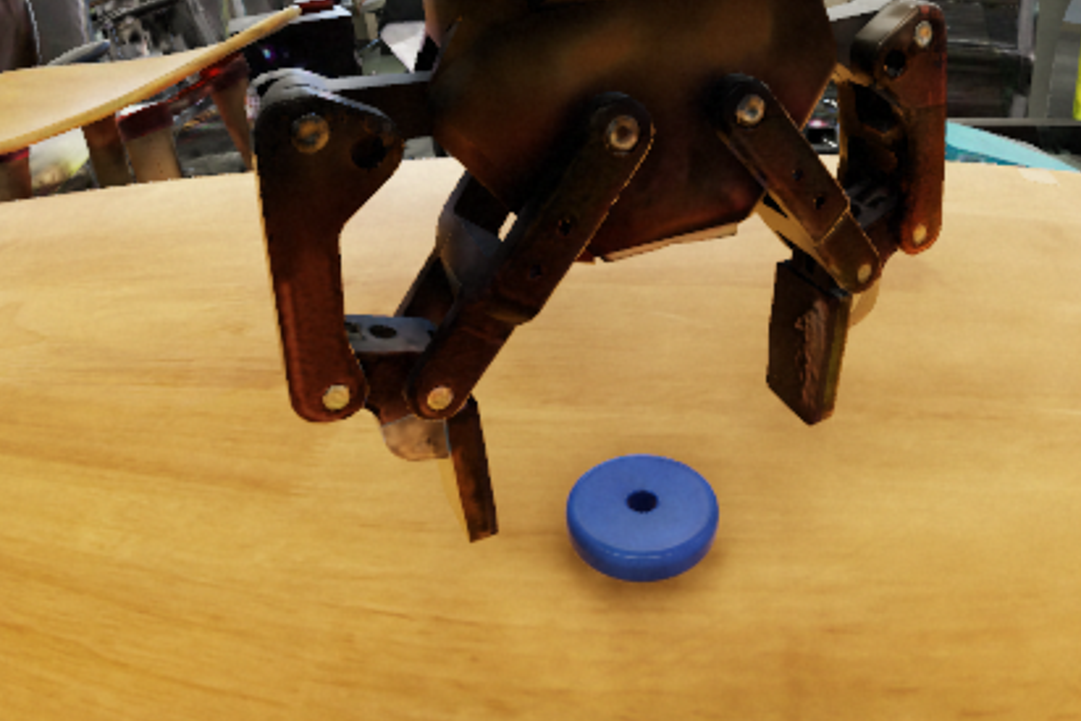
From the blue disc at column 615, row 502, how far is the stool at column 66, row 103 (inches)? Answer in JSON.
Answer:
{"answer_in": 27.2}
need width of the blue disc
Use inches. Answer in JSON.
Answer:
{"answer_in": 1.5}
